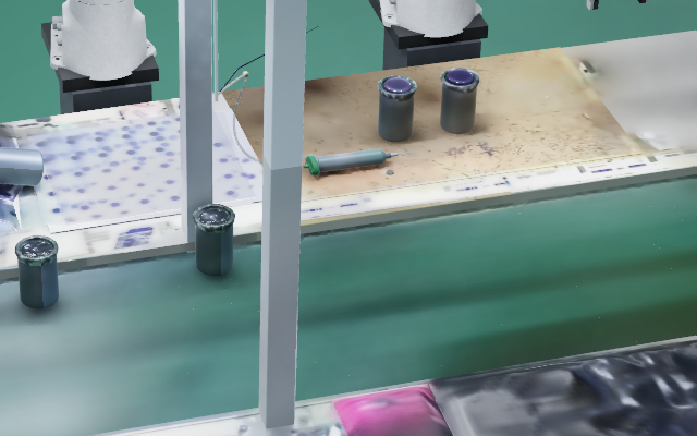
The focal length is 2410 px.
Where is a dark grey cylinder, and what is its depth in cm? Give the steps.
Location: (399, 128)
Edges: (379, 108), (413, 108)
Span in pixels = 413 - 379 = 34 px
Actual span ≈ 5.8 cm
Depth = focal length × actual span / span in pixels = 2410 × 5.8 / 34 = 411.1 cm
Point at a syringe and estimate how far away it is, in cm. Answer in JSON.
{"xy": [338, 162], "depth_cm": 397.5}
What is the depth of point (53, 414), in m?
3.483
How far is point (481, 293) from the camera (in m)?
3.753
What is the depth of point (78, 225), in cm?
384.0
